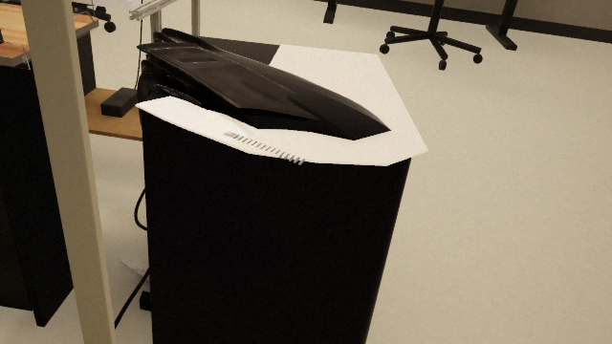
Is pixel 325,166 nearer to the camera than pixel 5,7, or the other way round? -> pixel 325,166
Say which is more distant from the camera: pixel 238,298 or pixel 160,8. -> pixel 160,8
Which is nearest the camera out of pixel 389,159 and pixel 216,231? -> pixel 389,159
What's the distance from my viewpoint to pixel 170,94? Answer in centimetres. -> 70.4
